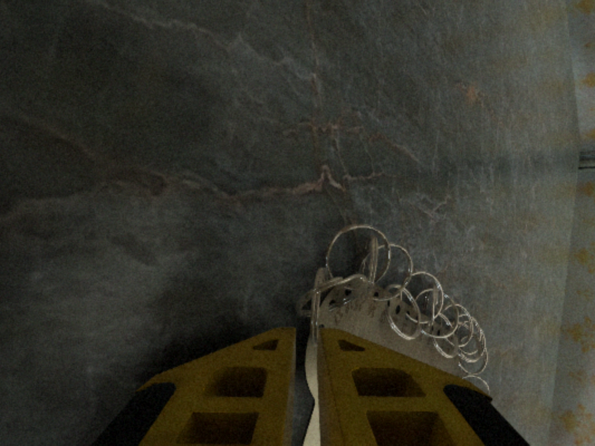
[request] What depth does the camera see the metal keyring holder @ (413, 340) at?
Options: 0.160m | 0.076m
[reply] 0.160m
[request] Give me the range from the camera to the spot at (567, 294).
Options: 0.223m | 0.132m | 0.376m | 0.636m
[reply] 0.636m
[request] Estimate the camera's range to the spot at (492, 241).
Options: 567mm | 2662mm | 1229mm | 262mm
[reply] 262mm
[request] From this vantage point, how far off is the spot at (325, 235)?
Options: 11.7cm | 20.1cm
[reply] 11.7cm
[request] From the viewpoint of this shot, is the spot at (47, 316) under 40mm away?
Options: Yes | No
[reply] No
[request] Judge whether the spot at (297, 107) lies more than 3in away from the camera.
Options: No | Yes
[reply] Yes
